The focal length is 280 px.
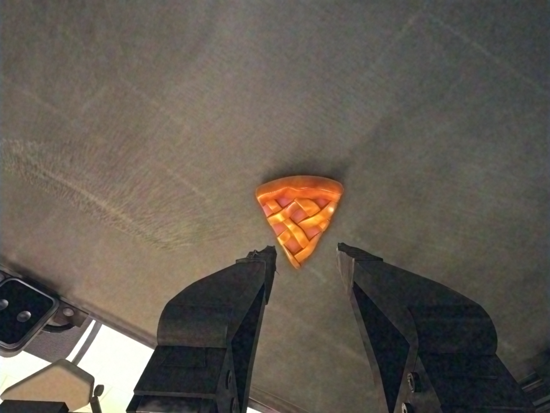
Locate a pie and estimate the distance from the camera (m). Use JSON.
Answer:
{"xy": [295, 197], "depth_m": 0.180}

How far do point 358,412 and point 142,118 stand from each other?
0.361 meters

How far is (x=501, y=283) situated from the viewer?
22.4cm

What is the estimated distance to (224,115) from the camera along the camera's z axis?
0.175 meters

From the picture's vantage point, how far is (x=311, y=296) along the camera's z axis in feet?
0.780

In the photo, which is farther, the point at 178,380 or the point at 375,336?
the point at 375,336

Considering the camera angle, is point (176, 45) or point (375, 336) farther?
point (176, 45)

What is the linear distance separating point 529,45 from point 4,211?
1.190 ft

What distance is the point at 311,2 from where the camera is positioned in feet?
0.484

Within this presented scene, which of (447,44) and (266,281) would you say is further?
(447,44)

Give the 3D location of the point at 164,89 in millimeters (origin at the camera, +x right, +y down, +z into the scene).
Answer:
(-67, -71, 170)

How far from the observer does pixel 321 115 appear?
0.172 m

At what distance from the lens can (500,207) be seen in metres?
0.195

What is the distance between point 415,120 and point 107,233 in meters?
0.234

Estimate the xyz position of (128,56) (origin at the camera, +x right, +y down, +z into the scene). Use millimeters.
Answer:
(-86, -88, 162)

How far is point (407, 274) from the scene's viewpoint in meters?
0.099

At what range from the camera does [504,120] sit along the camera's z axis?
0.556ft

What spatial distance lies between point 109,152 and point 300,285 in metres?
0.174
